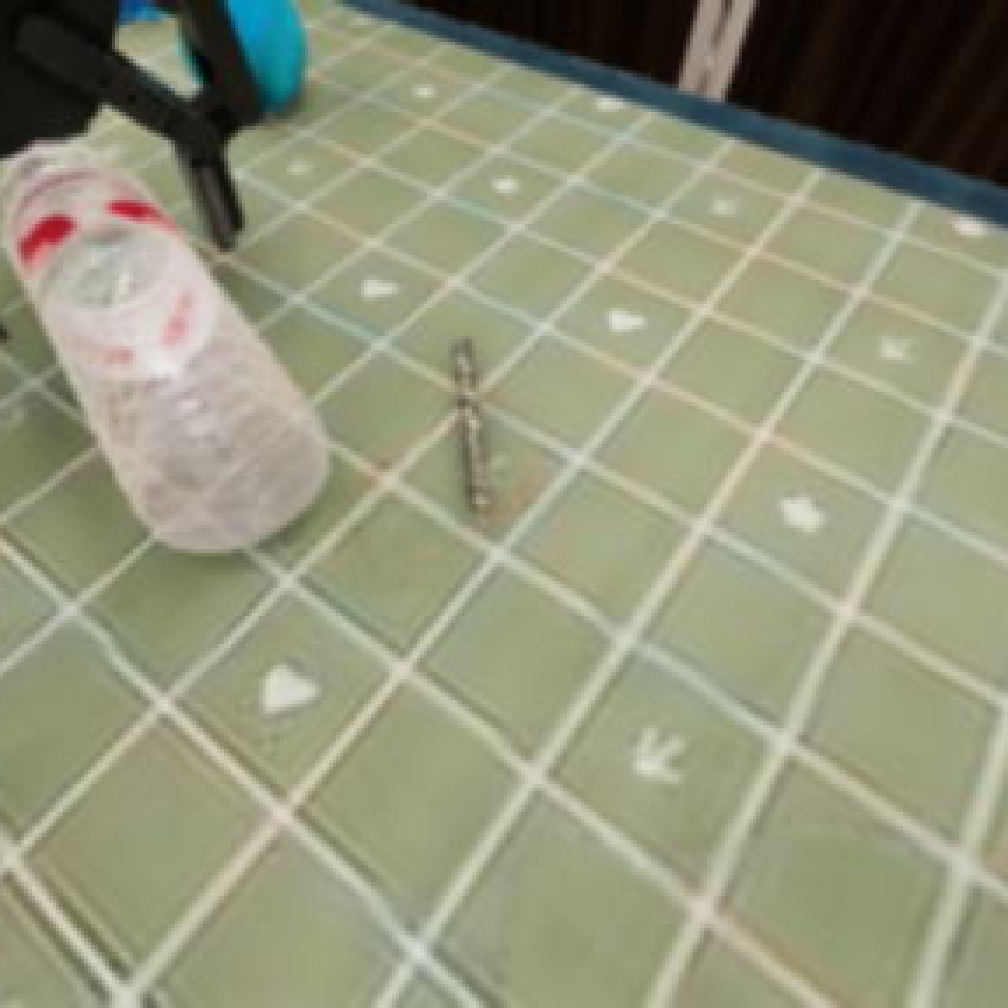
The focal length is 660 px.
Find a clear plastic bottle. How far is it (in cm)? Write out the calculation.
Location: (124, 320)
Endpoints: (73, 385), (226, 294)
Apparent size = √((226 − 73)² + (385 − 294)²) = 178 px
Actual size ≈ 5.4 cm
Depth = focal length × actual size / apparent size = 660 × 5.4 / 178 = 20.0 cm
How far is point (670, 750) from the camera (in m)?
0.182
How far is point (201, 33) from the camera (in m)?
0.211
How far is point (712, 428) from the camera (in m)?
0.244
